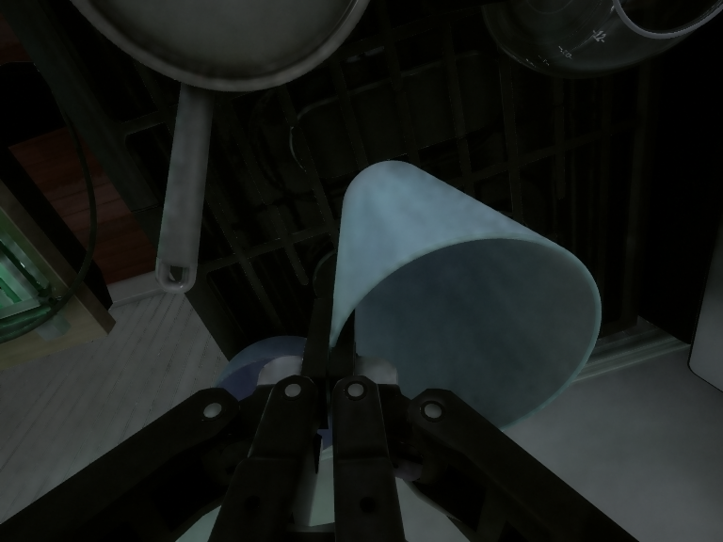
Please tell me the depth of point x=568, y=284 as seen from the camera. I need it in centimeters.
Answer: I'd say 13.1cm.
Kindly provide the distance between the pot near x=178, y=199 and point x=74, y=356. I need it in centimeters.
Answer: Just about 110.3cm.
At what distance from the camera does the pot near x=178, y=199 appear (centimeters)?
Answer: I'd estimate 27.8cm.
